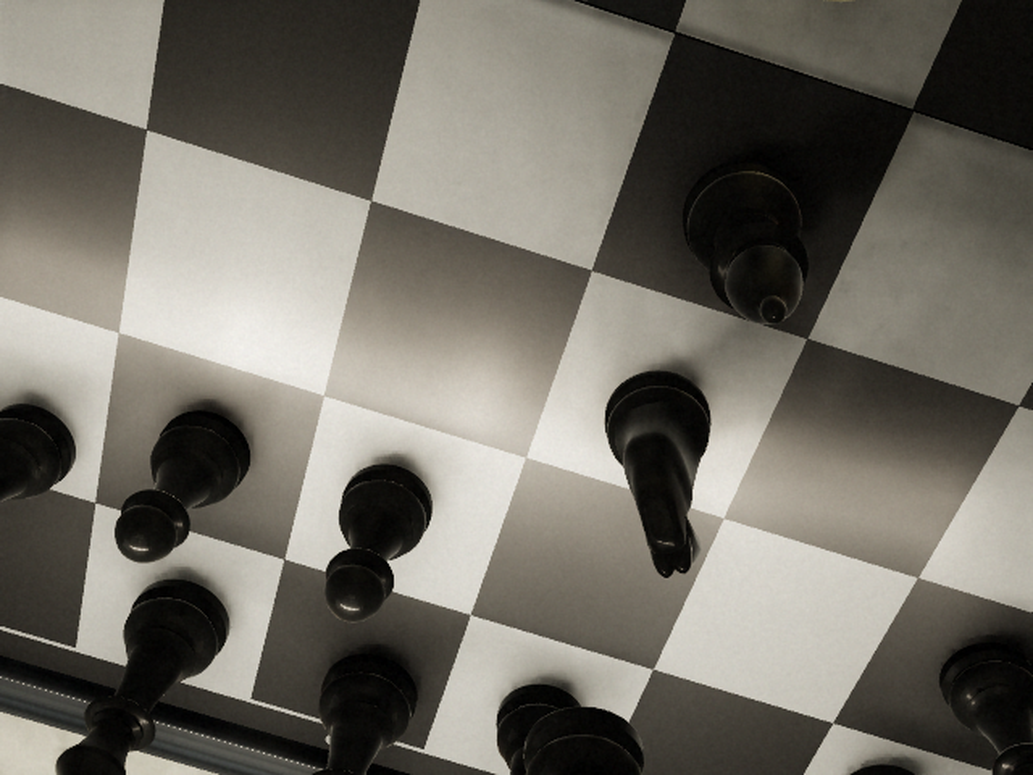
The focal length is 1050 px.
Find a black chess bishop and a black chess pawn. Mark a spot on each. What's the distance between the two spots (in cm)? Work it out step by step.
Black chess bishop: at (764, 218), depth ≈ 10.9 cm
Black chess pawn: at (381, 527), depth ≈ 13.2 cm
Offset in the image plane ≈ 5.5 cm
Depth offset = 13.2 - 10.9 = 2.3 cm
Distance = sqrt(offset in the image plane^2 + depth offset^2) = sqrt(5.5^2 + 2.3^2) = 6.0 cm
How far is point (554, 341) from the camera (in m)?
0.131
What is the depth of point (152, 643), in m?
0.144
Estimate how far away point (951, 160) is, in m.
0.117
